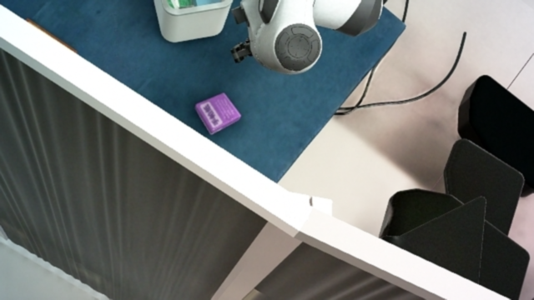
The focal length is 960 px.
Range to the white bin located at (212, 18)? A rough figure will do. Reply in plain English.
Close to 1.9 m.
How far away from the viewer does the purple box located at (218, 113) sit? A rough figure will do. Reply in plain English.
Around 1.9 m.
